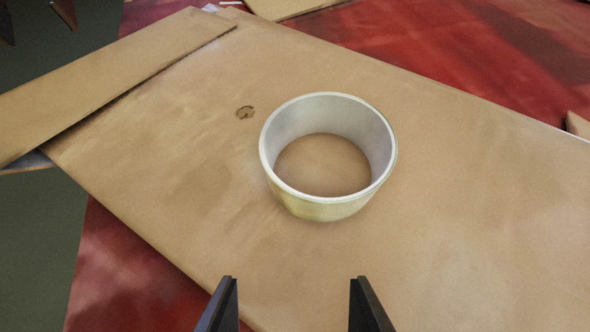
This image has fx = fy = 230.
Q1. How far off are the gripper fingertips from the brown cardboard strip located at (21,124) in centimeters? Just the number.
A1. 29.9

Q2. tcp to the tape roll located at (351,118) along the approach axis, how far
Give it in centimeters. Just the number.
A2. 9.3

Q3. left/right distance from the fingertips to the tape roll
Give it in centimeters.
A3. right: 4.5

